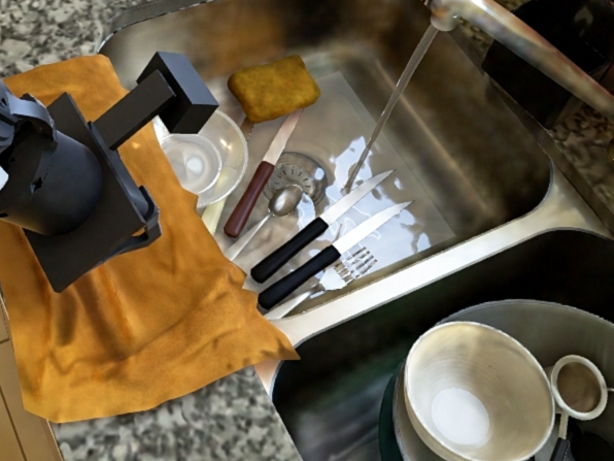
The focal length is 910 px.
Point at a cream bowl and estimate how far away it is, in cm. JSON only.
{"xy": [504, 389], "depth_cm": 70.8}
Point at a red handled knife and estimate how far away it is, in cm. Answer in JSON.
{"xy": [262, 176], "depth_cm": 91.2}
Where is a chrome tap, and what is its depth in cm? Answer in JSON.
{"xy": [509, 32], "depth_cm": 68.4}
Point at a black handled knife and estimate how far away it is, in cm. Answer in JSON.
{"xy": [261, 271], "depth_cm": 84.8}
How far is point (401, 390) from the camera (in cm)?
68.8
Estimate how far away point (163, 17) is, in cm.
87.9
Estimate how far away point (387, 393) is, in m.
0.73
